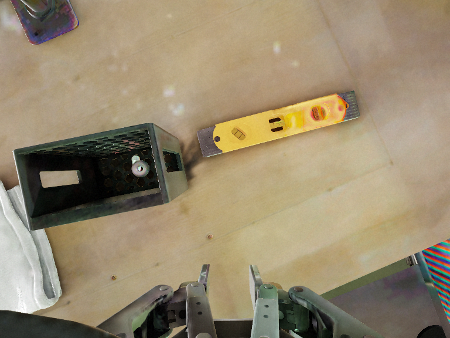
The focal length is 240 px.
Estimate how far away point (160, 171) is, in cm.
22.2
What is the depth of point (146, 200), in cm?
22.2
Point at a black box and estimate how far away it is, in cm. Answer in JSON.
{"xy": [96, 196], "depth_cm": 33.9}
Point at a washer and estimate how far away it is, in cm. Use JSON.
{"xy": [139, 173], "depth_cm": 34.3}
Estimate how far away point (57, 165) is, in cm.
27.2
